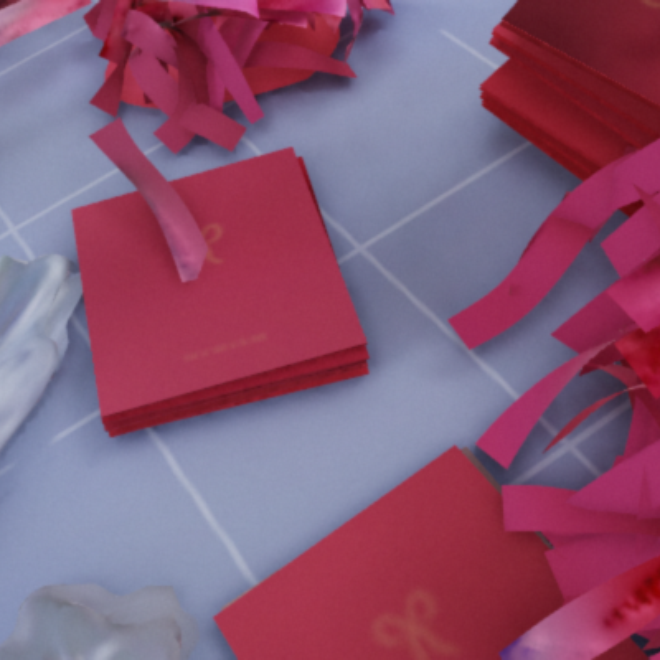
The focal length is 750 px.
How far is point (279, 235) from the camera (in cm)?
41.8
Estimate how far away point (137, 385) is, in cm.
38.3
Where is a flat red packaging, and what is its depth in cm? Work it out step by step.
Location: (261, 256)
Edge pixels: (86, 314), (329, 245)
Apparent size = √((329 - 86)² + (314 - 245)²) = 253 px
Real size ≈ 13.9 cm
Depth = focal length · real size / apparent size = 750 · 13.9 / 253 = 41.2 cm
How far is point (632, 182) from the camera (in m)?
0.336
